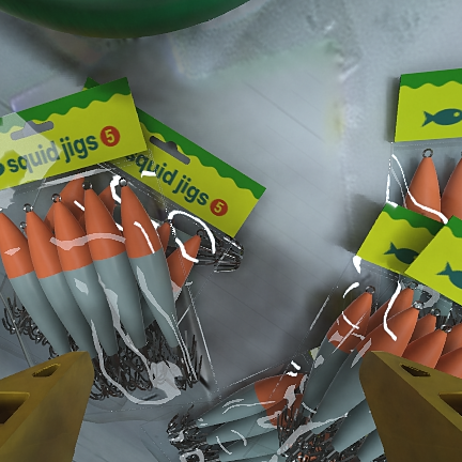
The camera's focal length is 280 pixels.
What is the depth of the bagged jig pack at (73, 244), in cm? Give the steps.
True span ≈ 15.6 cm
Endpoints: (29, 107), (131, 420)
Span in the image = √((131 - 29)² + (420 - 107)²) = 329 px
Distance from the camera = focal length × true span / span in the image = 280 × 15.6 / 329 = 13.3 cm
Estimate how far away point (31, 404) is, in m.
0.068
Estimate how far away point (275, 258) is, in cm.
16.5
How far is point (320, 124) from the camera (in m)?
0.143
